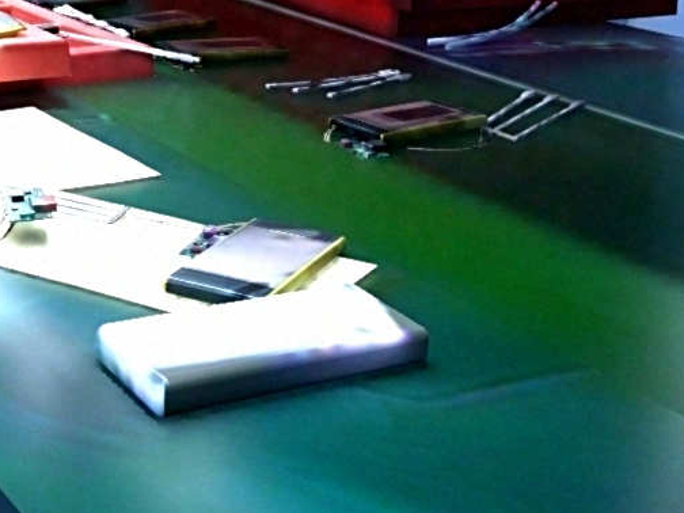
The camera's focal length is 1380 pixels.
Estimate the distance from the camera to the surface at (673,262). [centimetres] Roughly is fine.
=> 80
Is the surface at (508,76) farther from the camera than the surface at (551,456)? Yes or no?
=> yes
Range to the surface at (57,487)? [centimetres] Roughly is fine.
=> 51
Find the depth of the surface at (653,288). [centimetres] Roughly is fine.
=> 76
